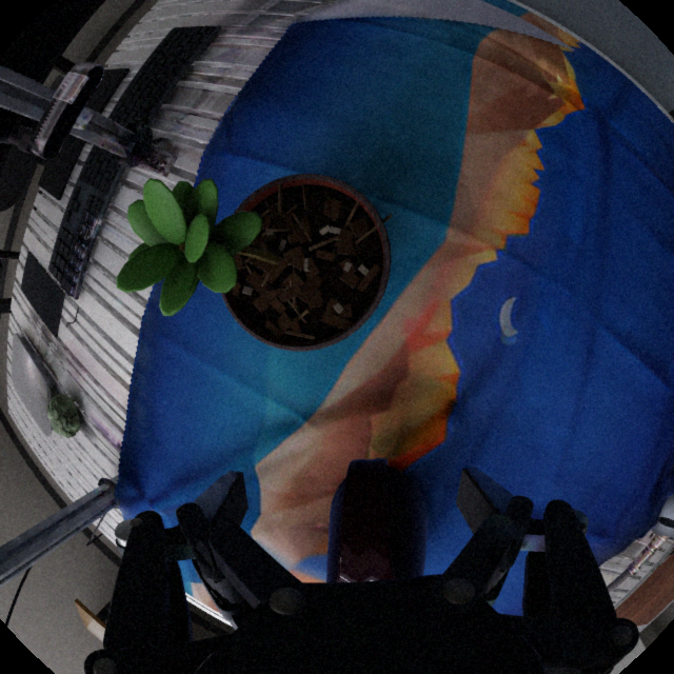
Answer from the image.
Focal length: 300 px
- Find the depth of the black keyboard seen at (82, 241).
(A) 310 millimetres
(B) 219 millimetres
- (A)
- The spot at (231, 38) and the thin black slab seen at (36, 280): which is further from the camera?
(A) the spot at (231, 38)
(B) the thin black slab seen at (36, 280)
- (B)
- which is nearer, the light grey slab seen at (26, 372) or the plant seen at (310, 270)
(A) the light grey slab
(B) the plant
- (B)
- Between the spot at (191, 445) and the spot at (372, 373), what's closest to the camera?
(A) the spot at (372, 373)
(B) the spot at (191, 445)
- (A)
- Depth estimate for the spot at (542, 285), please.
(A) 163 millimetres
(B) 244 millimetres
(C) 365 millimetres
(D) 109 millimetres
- (B)
